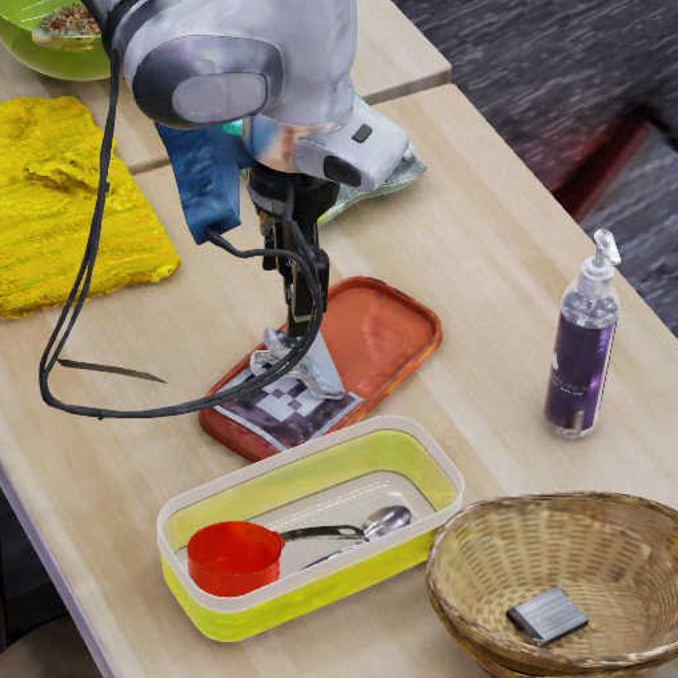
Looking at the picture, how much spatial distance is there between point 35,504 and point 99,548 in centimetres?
7.0

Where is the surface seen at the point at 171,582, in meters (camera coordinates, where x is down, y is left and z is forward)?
(0.187, 0.129, 1.583)

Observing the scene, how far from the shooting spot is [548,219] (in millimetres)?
1950

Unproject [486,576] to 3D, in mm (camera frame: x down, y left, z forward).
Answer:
(184, -115, 1595)

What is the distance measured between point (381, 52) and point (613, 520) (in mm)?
688

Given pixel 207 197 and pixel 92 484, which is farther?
pixel 92 484

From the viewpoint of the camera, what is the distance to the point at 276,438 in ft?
5.649

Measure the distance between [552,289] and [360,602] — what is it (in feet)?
1.339

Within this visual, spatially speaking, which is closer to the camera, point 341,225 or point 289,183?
point 289,183

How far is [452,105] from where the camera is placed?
206.5 cm

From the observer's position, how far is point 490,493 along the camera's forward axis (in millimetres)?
1701

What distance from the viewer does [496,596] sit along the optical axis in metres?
1.597

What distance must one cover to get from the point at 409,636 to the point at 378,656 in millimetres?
31

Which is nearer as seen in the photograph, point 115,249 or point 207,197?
point 207,197

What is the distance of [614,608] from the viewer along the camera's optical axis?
160.0cm

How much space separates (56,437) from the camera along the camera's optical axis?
172.0 cm

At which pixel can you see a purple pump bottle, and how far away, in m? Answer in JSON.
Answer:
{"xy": [598, 324], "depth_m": 1.653}

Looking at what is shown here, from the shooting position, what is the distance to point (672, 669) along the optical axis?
1.583 metres

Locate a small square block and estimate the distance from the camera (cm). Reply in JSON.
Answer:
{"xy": [546, 608], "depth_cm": 158.0}
